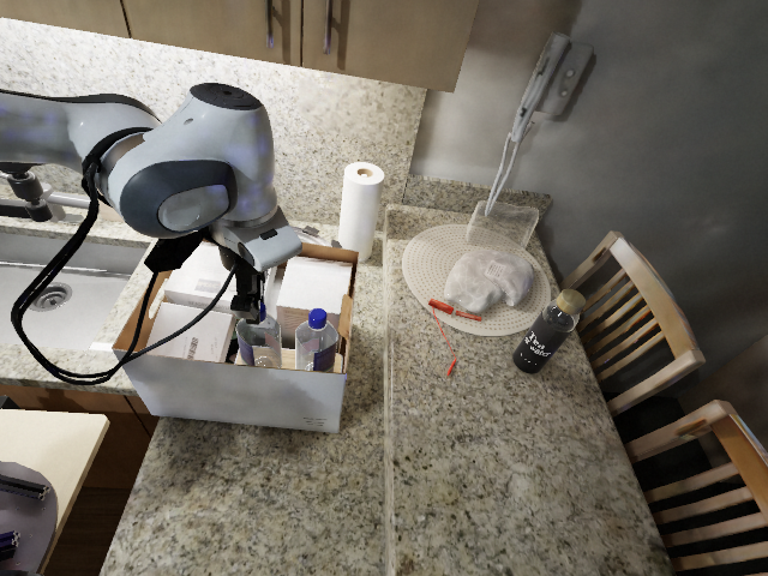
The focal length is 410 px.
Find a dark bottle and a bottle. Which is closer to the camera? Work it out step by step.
Dark bottle: pixel (549, 319), depth ≈ 82.8 cm
Bottle: pixel (316, 342), depth ≈ 68.7 cm
Compare the depths: 68.7 < 82.8
Closer to the camera: bottle
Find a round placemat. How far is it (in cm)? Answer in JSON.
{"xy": [430, 281], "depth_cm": 109.4}
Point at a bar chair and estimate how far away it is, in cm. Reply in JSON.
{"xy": [666, 310], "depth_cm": 105.5}
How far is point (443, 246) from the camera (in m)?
1.200
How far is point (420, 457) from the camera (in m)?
0.776
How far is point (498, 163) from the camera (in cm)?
123.0
